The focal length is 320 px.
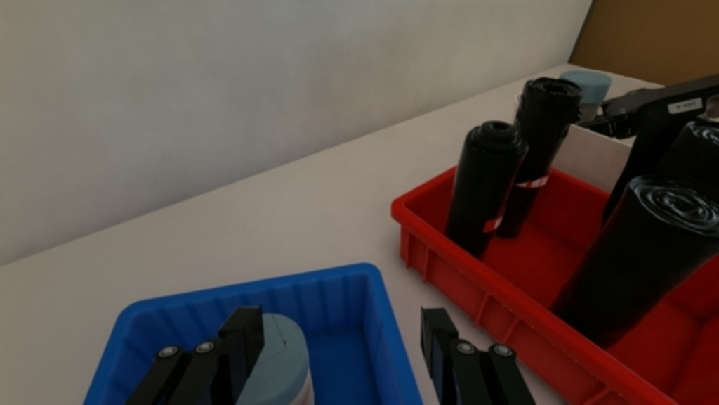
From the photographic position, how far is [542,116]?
255mm

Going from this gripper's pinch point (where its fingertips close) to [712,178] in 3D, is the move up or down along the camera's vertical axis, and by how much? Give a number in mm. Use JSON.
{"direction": "up", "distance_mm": 60}

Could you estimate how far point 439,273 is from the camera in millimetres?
286

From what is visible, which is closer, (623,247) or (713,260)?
(623,247)

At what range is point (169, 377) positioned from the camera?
3.26 inches

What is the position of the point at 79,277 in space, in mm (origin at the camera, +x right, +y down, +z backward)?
(-277, 74, -315)

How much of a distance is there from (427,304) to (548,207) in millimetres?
173

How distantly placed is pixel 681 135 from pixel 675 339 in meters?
0.17

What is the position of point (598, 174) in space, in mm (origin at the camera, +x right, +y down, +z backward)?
(238, -28, -317)

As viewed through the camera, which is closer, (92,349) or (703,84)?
(92,349)

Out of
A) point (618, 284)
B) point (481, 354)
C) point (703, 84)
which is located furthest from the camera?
point (703, 84)

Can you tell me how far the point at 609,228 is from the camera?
6.92 inches

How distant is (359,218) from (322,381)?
7.26 inches

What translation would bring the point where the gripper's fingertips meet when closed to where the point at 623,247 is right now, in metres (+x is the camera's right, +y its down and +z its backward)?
(0.145, -0.023, -0.044)

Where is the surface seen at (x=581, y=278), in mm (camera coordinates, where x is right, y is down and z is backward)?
(136, 46, -196)

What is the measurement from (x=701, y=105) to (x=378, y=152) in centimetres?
34.6

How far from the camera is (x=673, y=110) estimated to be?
0.29 metres

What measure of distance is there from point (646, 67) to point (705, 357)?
769mm

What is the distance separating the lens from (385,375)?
201 millimetres

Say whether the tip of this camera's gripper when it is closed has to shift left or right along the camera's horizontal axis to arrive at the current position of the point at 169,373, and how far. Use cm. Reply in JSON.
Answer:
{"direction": "left", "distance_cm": 4.3}

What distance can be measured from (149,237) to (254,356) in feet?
1.04

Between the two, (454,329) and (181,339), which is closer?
(454,329)

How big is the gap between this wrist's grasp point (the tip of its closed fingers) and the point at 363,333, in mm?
155

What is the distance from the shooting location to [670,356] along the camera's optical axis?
250mm

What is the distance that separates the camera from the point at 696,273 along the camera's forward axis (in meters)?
0.26

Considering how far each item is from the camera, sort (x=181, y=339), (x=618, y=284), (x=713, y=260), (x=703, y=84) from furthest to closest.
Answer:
(x=703, y=84), (x=713, y=260), (x=181, y=339), (x=618, y=284)

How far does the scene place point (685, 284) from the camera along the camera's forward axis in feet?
0.89
